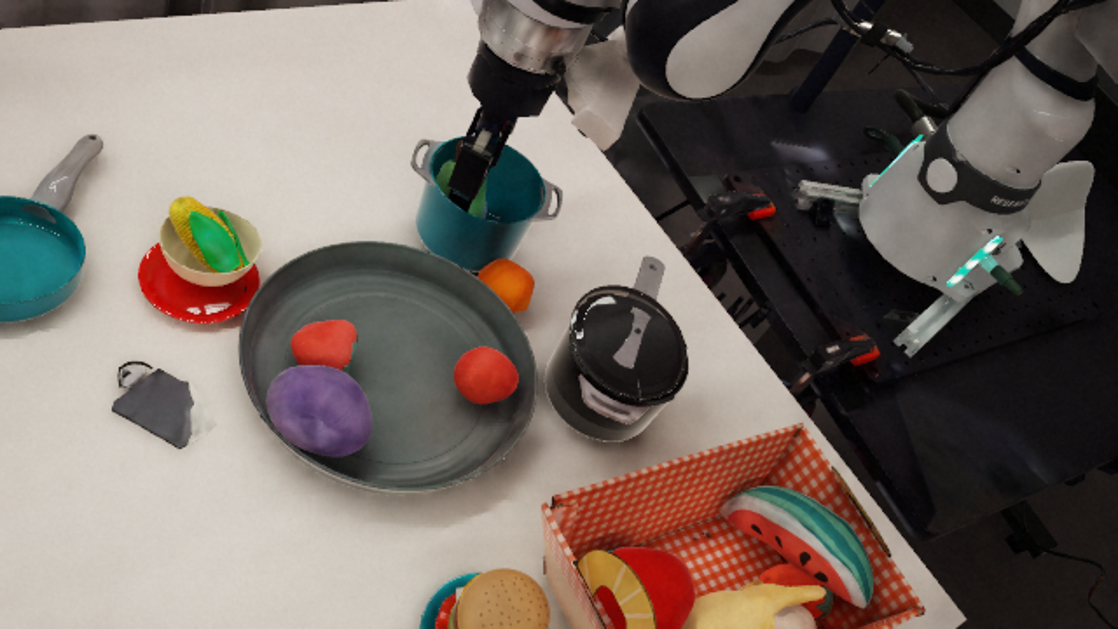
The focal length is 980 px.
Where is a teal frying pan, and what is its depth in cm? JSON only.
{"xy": [44, 247], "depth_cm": 79.5}
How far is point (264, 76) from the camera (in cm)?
101.5
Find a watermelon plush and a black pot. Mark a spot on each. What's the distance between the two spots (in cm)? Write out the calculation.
Watermelon plush: at (839, 568), depth ≈ 76.2 cm
Black pot: at (584, 393), depth ≈ 80.6 cm
Gap in the image plane ≈ 23.8 cm
Depth gap = 80.6 - 76.2 = 4.4 cm
Total distance = sqrt(gap in the image plane^2 + depth gap^2) = sqrt(23.8^2 + 4.4^2) = 24.2 cm
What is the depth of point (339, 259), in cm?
86.8
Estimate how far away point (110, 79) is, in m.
0.936
